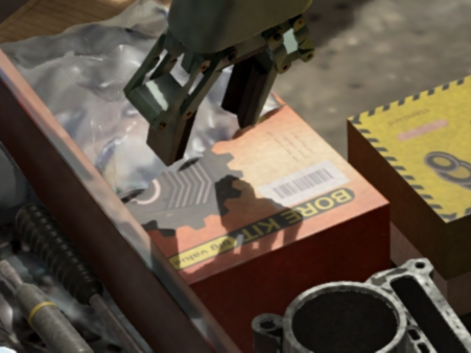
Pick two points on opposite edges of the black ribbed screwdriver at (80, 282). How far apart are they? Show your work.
Real size ≈ 1.9 cm
Opposite edges: (68, 292), (94, 271)
Size in pixels = √((94 − 68)² + (292 − 271)²) = 33 px
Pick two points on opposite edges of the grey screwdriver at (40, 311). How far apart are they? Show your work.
Real size ≈ 1.8 cm
Opposite edges: (28, 321), (52, 302)
Size in pixels = √((52 − 28)² + (321 − 302)²) = 31 px
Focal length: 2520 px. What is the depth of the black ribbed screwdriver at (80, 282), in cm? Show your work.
Depth = focal length × real size / size in pixels = 2520 × 1.9 / 33 = 145.1 cm
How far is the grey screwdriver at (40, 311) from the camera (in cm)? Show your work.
Depth = focal length × real size / size in pixels = 2520 × 1.8 / 31 = 146.3 cm
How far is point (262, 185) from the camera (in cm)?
155.9
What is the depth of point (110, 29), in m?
1.677
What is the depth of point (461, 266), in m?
1.547
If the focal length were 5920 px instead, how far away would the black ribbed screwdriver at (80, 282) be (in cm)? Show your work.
Depth = focal length × real size / size in pixels = 5920 × 1.9 / 33 = 340.8 cm
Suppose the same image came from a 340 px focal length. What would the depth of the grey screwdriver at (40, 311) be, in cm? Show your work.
Depth = focal length × real size / size in pixels = 340 × 1.8 / 31 = 19.7 cm
